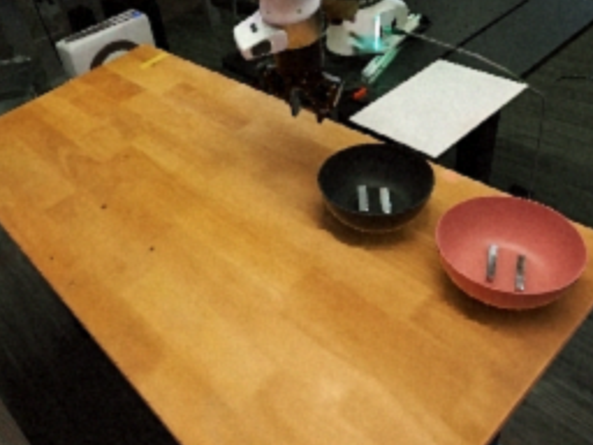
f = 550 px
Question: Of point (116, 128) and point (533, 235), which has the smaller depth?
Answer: point (533, 235)

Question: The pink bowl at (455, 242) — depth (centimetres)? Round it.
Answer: 82 centimeters

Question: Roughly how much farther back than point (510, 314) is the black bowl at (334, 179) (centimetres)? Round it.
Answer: 17 centimeters

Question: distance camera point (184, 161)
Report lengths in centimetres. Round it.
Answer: 104 centimeters

